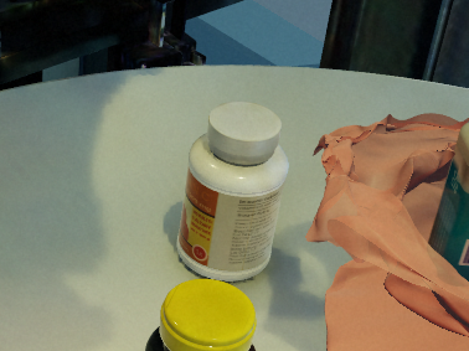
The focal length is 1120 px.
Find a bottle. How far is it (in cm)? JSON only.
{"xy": [230, 206], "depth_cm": 62.0}
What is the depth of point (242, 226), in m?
0.628
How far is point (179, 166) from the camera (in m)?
0.746
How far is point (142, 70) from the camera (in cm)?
84.3
